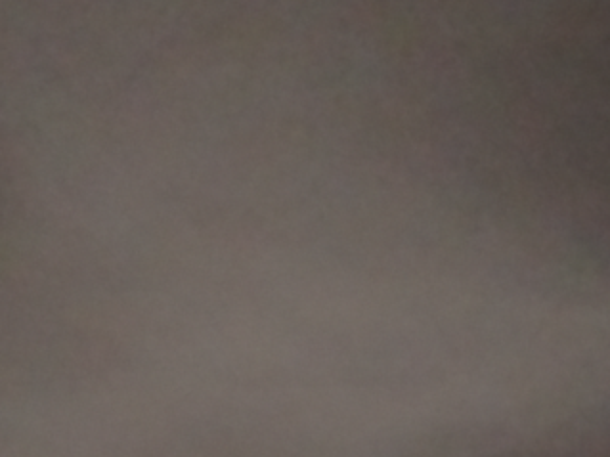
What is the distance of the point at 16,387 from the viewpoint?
0.099 m

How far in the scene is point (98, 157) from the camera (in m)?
0.084

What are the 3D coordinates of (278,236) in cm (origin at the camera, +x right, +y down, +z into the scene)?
(-0.1, 0.0, 8.9)

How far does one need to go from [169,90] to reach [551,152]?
20 mm

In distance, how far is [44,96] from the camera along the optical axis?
8.0 centimetres

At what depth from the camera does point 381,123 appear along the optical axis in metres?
0.083

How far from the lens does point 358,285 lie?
0.093 m

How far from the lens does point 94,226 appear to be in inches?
3.46

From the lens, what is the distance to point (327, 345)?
0.317 ft

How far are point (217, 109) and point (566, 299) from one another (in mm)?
25

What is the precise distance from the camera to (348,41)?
0.079 m

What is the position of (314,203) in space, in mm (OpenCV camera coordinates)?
(1, -1, 87)

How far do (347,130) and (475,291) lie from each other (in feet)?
0.051

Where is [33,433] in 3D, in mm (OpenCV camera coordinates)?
(-17, 13, 102)

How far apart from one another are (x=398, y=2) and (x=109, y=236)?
0.87 inches

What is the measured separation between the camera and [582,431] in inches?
4.11
